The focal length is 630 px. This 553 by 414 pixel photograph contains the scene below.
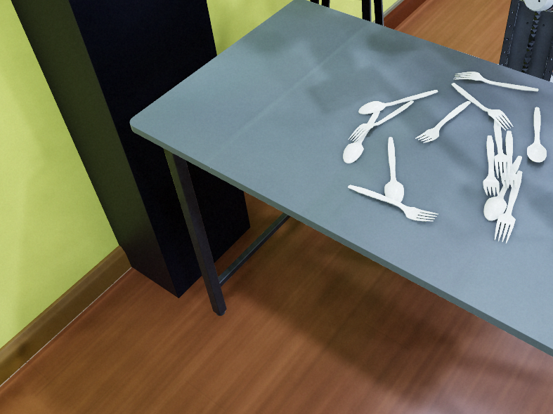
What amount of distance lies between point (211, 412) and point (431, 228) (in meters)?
0.893

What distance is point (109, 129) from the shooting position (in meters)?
1.429

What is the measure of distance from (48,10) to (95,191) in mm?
616

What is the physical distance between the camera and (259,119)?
4.154 feet

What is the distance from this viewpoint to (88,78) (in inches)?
52.36

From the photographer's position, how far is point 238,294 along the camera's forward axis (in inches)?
74.25

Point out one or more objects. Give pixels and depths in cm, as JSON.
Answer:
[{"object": "white plastic spoon", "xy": [533, 152], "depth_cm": 112.7}, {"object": "white plastic fork", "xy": [514, 192], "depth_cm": 106.6}]

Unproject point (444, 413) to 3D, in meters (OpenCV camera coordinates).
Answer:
(0.421, 0.519, 1.581)

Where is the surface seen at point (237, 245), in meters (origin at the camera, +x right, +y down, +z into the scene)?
(-0.125, 0.121, 2.013)

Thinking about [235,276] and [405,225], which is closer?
[405,225]

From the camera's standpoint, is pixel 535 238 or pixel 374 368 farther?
pixel 374 368

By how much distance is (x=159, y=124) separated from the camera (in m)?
1.285

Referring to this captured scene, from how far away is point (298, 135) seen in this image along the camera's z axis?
1.224 m

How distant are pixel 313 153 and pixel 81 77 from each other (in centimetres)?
54.2

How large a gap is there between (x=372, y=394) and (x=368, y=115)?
2.547 ft

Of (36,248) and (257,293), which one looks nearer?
(36,248)

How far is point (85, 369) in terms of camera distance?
1.769m

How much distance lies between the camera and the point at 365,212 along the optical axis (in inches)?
42.27
